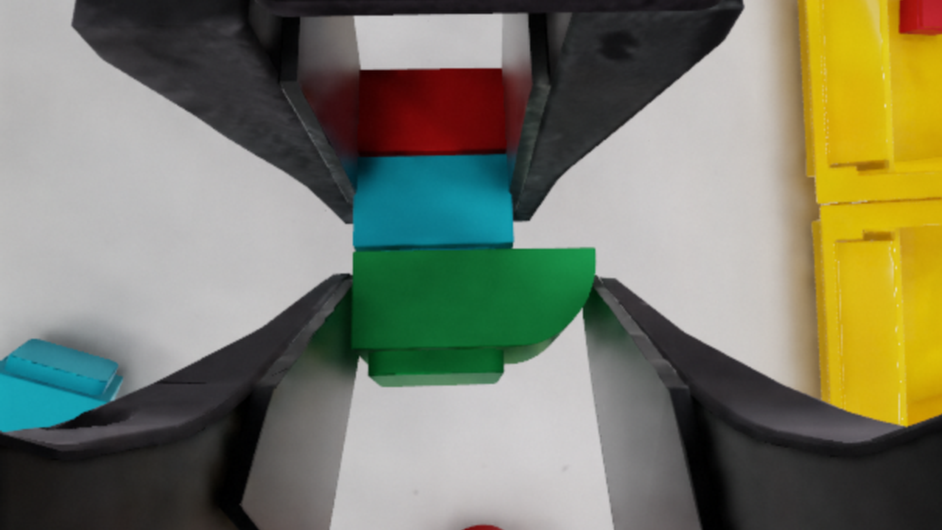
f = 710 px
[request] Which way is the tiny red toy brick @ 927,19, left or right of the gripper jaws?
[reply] right
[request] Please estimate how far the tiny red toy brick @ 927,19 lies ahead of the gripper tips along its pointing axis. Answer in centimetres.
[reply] roughly 19.5 centimetres
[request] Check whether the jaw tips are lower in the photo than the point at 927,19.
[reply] yes
